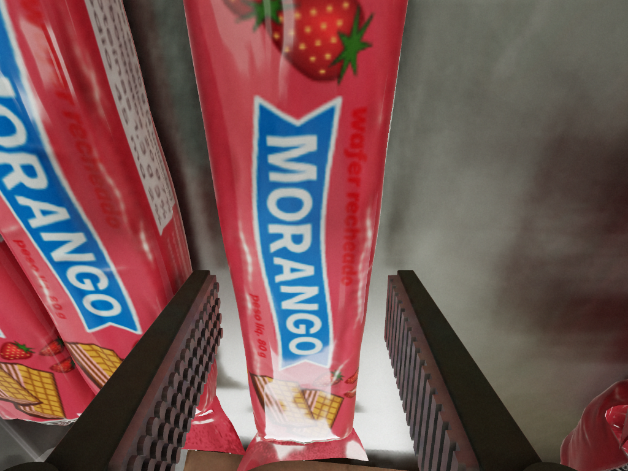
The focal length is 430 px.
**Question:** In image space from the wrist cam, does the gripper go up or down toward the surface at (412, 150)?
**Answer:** up

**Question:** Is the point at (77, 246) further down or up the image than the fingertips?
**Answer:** up

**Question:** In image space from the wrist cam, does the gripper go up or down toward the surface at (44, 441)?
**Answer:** down

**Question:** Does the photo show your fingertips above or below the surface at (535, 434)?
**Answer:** above

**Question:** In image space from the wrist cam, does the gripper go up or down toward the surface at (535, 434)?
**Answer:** down

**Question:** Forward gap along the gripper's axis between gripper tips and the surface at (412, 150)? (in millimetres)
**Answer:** 6

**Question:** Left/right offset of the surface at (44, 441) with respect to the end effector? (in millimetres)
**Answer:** 129 to the left

